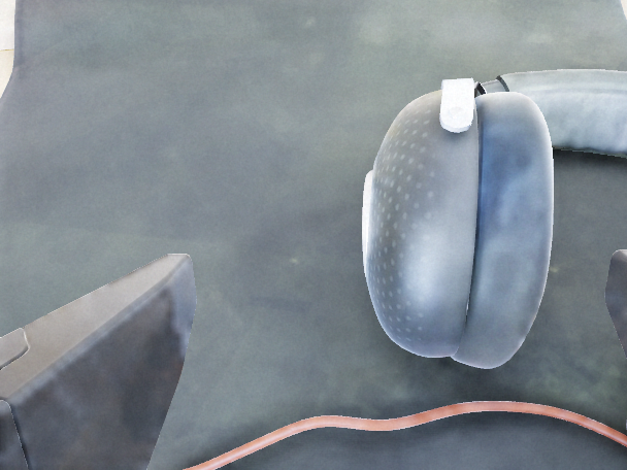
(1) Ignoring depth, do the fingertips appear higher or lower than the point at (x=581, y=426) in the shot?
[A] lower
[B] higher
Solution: [B] higher
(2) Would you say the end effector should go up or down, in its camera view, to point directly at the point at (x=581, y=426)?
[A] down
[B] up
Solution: [A] down
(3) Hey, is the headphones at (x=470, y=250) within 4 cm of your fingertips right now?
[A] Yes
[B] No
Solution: [B] No
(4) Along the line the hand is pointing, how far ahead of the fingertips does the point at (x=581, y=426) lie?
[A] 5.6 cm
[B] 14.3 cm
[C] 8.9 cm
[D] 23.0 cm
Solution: [C] 8.9 cm
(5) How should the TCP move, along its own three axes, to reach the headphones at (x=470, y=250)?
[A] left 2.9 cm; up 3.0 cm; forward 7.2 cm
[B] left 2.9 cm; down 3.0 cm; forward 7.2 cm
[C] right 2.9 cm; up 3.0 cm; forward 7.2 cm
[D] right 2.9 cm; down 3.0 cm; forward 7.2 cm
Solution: [D] right 2.9 cm; down 3.0 cm; forward 7.2 cm
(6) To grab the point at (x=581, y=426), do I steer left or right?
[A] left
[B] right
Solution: [B] right
